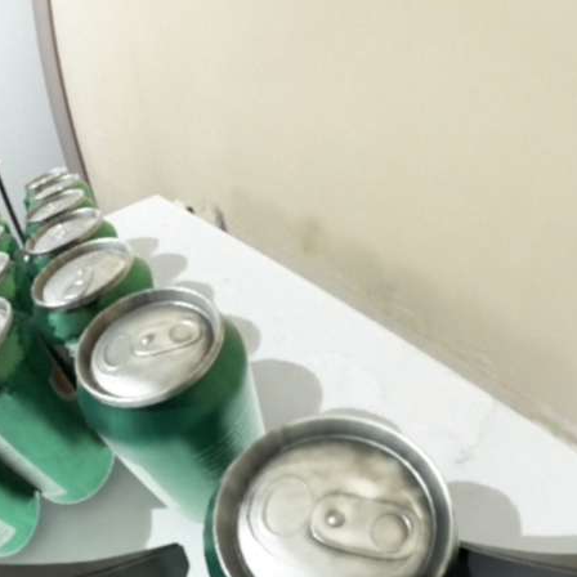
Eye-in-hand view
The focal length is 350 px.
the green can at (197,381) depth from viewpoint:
4 inches
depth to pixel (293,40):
11 inches
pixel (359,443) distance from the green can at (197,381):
2 inches
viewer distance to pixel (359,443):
3 inches
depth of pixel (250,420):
5 inches
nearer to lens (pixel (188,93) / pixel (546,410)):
pixel (546,410)
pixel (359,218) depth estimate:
13 inches
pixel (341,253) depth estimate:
15 inches
